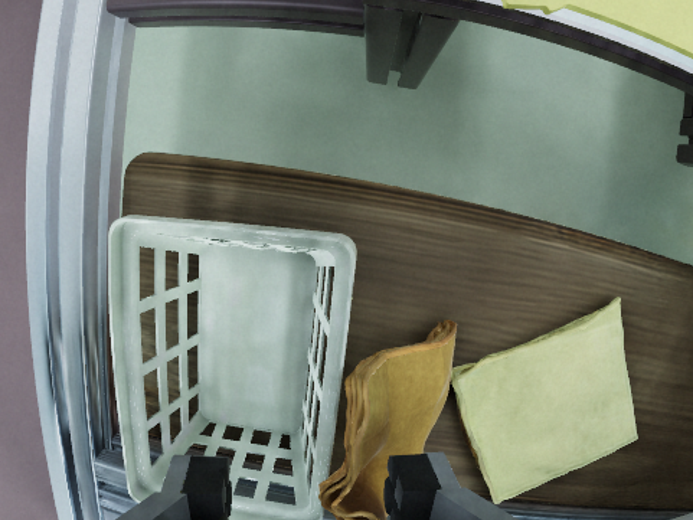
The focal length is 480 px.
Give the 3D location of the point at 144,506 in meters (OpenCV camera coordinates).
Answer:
(-0.043, 0.053, 0.087)

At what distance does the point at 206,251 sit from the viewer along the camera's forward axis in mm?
244

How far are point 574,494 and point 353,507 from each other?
176 millimetres

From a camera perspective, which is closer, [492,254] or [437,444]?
[492,254]

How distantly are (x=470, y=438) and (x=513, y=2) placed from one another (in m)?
0.215

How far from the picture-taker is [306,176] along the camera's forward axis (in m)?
0.236

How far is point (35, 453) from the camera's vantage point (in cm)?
43.6

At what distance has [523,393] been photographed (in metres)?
0.245

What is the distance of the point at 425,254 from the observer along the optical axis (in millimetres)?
241

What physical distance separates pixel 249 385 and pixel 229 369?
0.015m

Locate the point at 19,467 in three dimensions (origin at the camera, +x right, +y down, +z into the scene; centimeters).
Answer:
(-39.6, 24.8, 44.3)

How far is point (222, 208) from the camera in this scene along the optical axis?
24.1cm

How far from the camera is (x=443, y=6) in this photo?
0.158 meters

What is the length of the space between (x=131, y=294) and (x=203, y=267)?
5.6 cm

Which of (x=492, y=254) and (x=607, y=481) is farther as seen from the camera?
(x=607, y=481)

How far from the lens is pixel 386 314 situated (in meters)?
0.248
